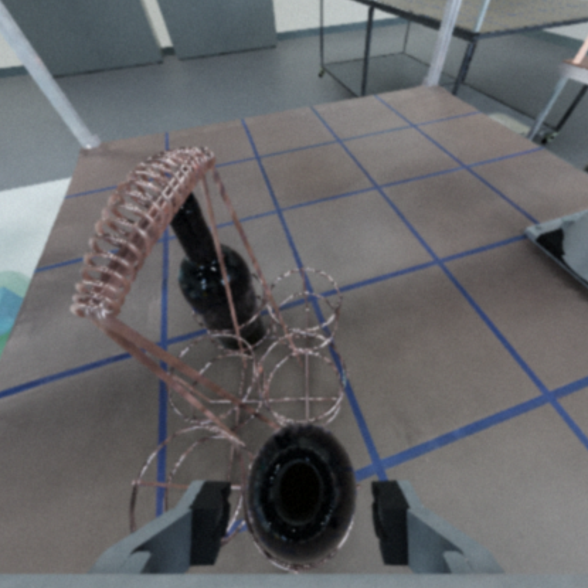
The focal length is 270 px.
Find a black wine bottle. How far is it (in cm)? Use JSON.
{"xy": [302, 500], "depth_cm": 27.4}
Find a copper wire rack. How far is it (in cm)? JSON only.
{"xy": [115, 329], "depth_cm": 8.1}
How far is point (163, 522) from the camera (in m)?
0.085
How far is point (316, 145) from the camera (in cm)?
75.3
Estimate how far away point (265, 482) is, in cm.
9.5
